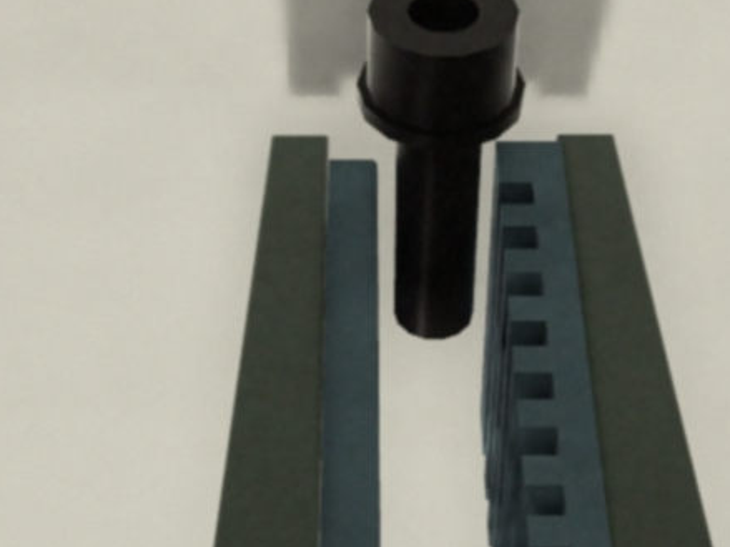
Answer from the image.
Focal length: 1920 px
### Give me the range from the camera to point (636,469). Report lengths in inches. Round it. Just the number.
4

### Give me the range from the camera to the black screw at (439,122). Report lengths in inches. Round it. Just the number.
4

### Give me the range from the camera to point (373,285). Report lengths in inches. Round it. Just the number.
4

